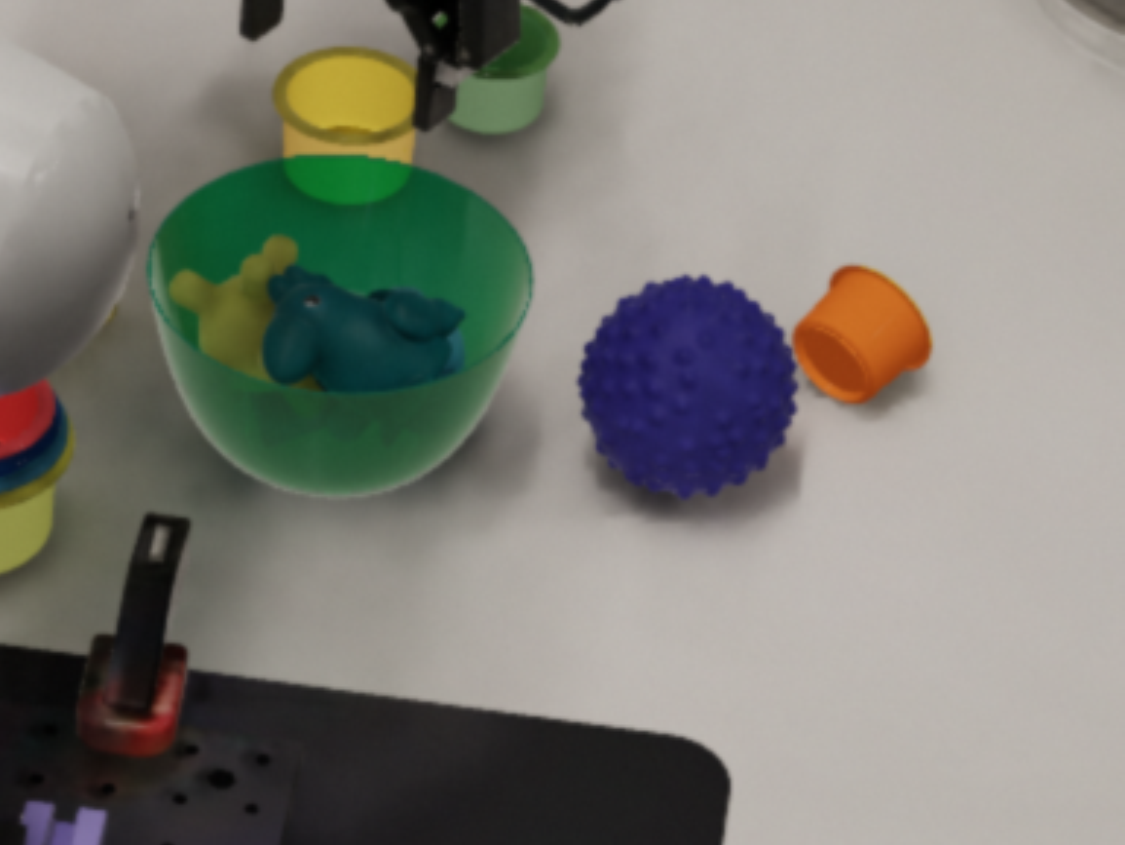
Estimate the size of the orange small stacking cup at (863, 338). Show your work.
Physical span ≈ 5.4 cm
Opposite edges: (826, 391), (902, 286)
Apparent span = √((902 − 826)² + (391 − 286)²) = 130 px
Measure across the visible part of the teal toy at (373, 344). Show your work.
Physical span ≈ 6.9 cm
Opposite edges: (272, 320), (446, 361)
Apparent span = √((446 − 272)² + (361 − 320)²) = 179 px
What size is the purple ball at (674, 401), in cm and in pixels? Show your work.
Physical span ≈ 8.4 cm
Opposite edges: (616, 467), (759, 306)
Apparent span = √((759 − 616)² + (467 − 306)²) = 215 px
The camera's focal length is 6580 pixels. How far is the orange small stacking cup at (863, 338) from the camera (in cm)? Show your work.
Depth = focal length × physical span ÷ apparent span = 6580 × 5.4 ÷ 130 = 273.3 cm
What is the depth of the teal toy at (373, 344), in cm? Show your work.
Depth = focal length × physical span ÷ apparent span = 6580 × 6.9 ÷ 179 = 253.6 cm
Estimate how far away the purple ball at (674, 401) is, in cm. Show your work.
Depth = focal length × physical span ÷ apparent span = 6580 × 8.4 ÷ 215 = 257.1 cm
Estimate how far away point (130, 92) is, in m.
2.793
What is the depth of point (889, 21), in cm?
283.7
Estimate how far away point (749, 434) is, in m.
2.556
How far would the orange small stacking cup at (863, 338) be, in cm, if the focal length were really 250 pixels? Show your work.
Depth = focal length × physical span ÷ apparent span = 250 × 5.4 ÷ 130 = 10.4 cm
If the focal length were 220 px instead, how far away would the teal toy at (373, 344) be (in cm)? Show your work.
Depth = focal length × physical span ÷ apparent span = 220 × 6.9 ÷ 179 = 8.5 cm
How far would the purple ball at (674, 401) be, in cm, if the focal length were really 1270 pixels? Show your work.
Depth = focal length × physical span ÷ apparent span = 1270 × 8.4 ÷ 215 = 49.6 cm
